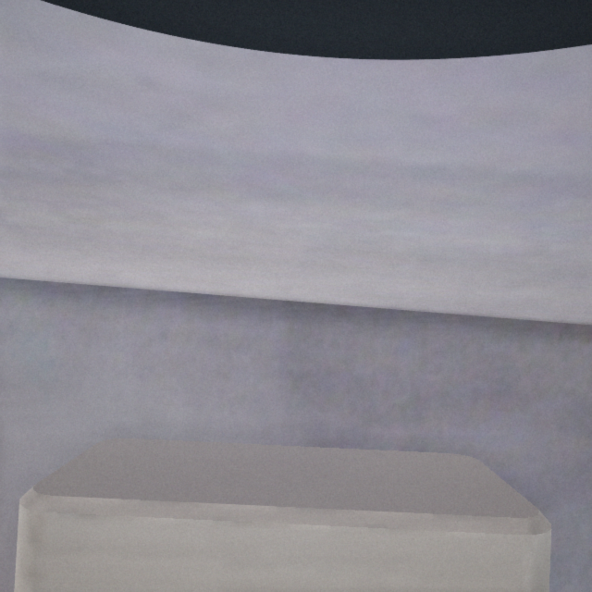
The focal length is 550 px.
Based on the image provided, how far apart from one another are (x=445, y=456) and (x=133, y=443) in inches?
1.71

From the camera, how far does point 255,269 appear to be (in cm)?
7.2

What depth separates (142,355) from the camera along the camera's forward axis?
12.3cm

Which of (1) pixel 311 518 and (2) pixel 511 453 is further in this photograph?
(2) pixel 511 453

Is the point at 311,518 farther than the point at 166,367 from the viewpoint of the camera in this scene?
No

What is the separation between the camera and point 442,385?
12.2 cm

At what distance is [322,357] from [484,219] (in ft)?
0.294

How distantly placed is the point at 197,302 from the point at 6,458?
0.055m

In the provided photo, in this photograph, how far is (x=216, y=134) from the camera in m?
0.024

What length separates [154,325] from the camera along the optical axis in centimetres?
12.4

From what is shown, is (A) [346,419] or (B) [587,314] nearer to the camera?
(B) [587,314]

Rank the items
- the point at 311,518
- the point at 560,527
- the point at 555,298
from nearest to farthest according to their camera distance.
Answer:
the point at 311,518
the point at 555,298
the point at 560,527

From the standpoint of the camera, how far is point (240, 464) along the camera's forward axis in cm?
6.9

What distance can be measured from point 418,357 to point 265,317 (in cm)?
3.5

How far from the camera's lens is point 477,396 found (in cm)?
12.2

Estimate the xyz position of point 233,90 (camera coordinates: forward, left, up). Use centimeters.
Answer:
(1.9, 0.2, 0.7)

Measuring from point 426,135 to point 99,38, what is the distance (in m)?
0.012

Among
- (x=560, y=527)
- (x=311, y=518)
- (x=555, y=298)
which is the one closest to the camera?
(x=311, y=518)

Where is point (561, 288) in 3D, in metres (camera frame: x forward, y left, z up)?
(0.065, -0.031, 0.001)

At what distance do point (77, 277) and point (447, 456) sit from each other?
7.6cm

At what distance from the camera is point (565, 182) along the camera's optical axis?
0.087 feet

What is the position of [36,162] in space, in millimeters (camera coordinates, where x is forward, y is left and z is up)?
(30, 14, 7)

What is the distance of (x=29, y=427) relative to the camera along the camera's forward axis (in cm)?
12.3
